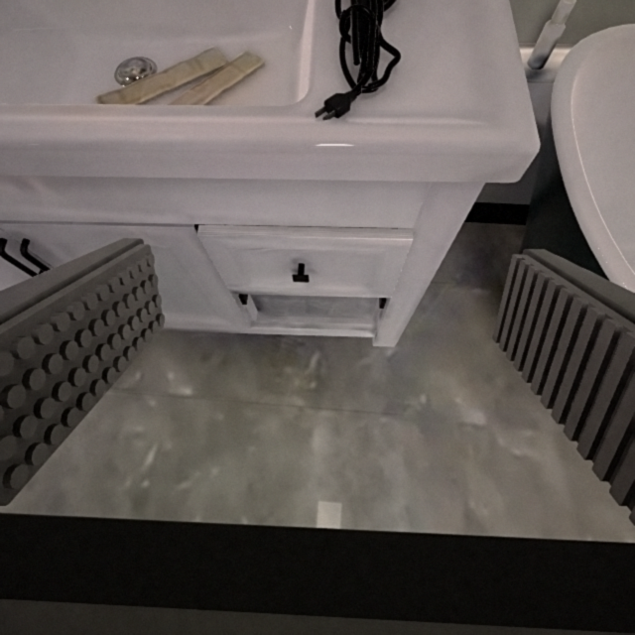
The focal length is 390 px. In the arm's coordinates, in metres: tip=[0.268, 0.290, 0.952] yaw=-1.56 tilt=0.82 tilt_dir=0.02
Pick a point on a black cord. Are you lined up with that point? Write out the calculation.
Black cord: pixel (379, 18)
Where the gripper would land if lowered straight down: (328, 446)
Error right in the picture: about 0.041 m
Error up in the picture: about 0.384 m
Picture right, in the arm's axes = (cos(yaw), sin(yaw)) = (cos(-1.56), sin(-1.56)) = (0.011, -1.000)
Picture up, in the arm's axes = (-sin(yaw), cos(yaw)) = (1.000, 0.011)
Move = error right * picture right + error up * picture up = 0.041 * (0.011, -1.000) + 0.384 * (1.000, 0.011) = (0.384, -0.037) m
New position = tip + move = (0.268, 0.290) + (0.384, -0.037) = (0.652, 0.253) m
Length of the move = sqrt(0.384^2 + (-0.037)^2) = 0.386 m
Lined up (within 0.02 m)? 0.386 >= 0.02, so no
